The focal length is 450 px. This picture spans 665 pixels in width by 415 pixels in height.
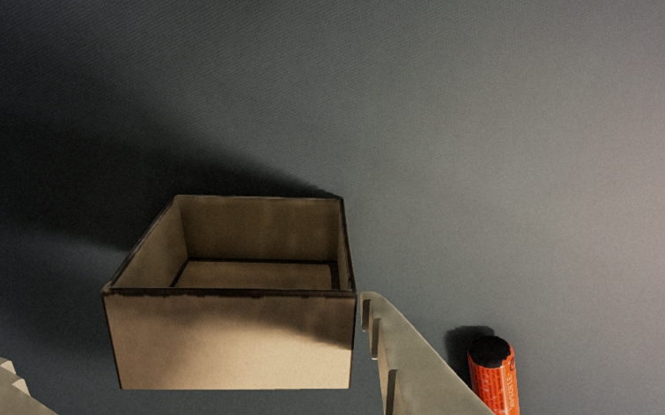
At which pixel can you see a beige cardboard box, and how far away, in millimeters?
(173, 303), 114 millimeters

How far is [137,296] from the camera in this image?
0.369ft

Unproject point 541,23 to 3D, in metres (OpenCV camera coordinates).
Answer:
(0.070, -0.062, 0.150)

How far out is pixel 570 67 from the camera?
15.6cm

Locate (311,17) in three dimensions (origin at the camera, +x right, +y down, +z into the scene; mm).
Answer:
(-7, -63, 146)

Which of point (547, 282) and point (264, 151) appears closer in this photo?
point (264, 151)

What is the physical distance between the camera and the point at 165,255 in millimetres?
155

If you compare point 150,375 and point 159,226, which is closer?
point 150,375

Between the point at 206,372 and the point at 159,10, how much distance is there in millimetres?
114

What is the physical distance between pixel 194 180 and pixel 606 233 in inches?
6.60

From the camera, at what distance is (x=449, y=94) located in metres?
0.158

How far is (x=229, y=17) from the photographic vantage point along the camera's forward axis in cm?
14.6

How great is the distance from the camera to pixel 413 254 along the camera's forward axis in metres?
0.186

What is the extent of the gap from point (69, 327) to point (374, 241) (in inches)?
5.48

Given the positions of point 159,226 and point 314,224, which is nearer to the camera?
point 159,226

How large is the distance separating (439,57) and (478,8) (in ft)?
0.063

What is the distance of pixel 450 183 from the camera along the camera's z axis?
17.3 cm

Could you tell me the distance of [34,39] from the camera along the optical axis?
0.147 meters
